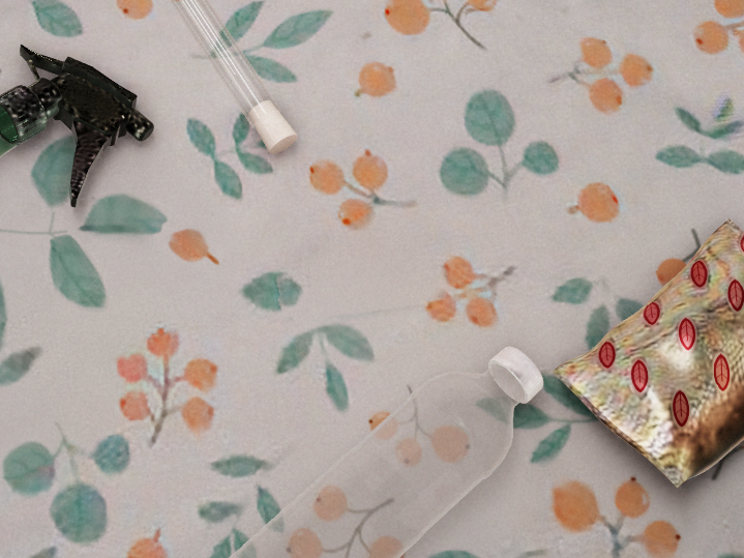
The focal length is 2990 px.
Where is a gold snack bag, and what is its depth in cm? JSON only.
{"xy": [701, 379], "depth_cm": 168.9}
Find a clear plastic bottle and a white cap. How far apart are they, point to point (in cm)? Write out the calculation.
Clear plastic bottle: at (362, 532), depth ≈ 161.8 cm
White cap: at (273, 131), depth ≈ 176.0 cm
Gap across the image ≈ 22.0 cm
Depth gap = 176.0 - 161.8 = 14.2 cm
Straight-line distance = √(gap across the image² + depth gap²) = √(22.0² + 14.2²) = 26.2 cm
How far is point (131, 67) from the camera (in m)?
1.791
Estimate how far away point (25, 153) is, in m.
1.763
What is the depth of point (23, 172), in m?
1.757
